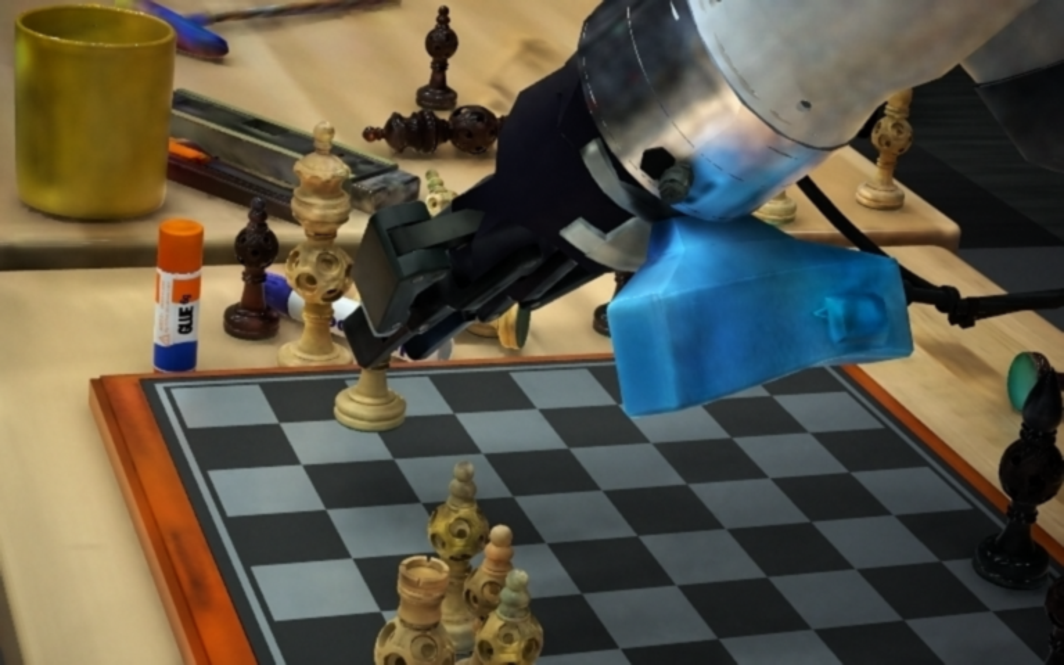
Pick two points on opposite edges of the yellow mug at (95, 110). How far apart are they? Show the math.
Physical size ≈ 8.4 cm
Endpoints: (15, 110), (171, 110)
Size in pixels = 171 − 15 = 156 px
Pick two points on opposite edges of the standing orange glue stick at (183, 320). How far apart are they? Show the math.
Physical size ≈ 2.0 cm
Endpoints: (155, 319), (199, 321)
Size in pixels = √((199 − 155)² + (321 − 319)²) = 44 px
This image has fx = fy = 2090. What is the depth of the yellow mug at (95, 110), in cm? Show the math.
Depth = focal length × physical size / size in pixels = 2090 × 8.4 / 156 = 112.5 cm
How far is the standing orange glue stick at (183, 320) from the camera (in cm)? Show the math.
Depth = focal length × physical size / size in pixels = 2090 × 2.0 / 44 = 95.0 cm
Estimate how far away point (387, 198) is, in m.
1.214
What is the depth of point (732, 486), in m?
0.892
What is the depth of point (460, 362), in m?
0.986
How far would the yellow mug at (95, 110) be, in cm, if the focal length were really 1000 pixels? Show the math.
Depth = focal length × physical size / size in pixels = 1000 × 8.4 / 156 = 53.8 cm
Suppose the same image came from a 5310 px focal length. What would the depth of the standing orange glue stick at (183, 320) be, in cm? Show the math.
Depth = focal length × physical size / size in pixels = 5310 × 2.0 / 44 = 241.4 cm
